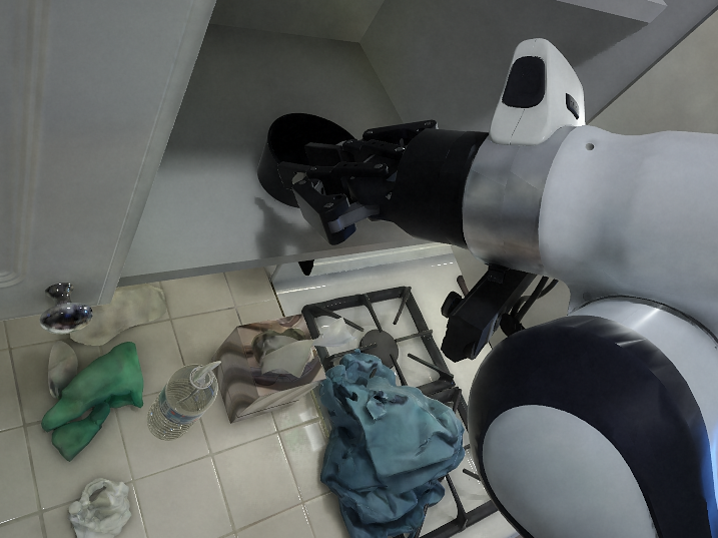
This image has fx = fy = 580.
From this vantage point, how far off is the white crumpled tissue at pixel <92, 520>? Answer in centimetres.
74.0
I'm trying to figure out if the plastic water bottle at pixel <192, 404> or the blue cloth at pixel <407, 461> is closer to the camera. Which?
plastic water bottle
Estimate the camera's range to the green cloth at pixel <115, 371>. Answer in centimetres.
80.7
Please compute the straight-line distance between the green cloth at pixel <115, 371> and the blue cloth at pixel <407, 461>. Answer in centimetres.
45.7
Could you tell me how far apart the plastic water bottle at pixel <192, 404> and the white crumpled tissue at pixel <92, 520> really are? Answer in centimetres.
20.1
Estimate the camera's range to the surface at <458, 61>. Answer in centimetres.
60.0
